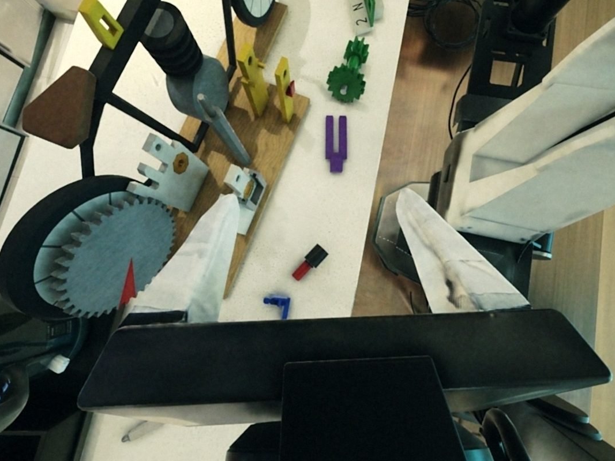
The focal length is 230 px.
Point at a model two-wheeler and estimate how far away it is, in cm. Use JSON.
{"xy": [235, 127], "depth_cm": 39.0}
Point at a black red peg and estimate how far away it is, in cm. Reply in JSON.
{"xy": [315, 253], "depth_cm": 33.0}
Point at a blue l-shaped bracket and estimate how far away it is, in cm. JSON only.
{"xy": [284, 302], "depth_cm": 35.3}
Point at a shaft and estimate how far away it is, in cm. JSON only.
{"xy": [131, 437], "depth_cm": 33.6}
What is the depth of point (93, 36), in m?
0.42
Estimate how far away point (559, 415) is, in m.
0.23
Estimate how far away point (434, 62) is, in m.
1.36
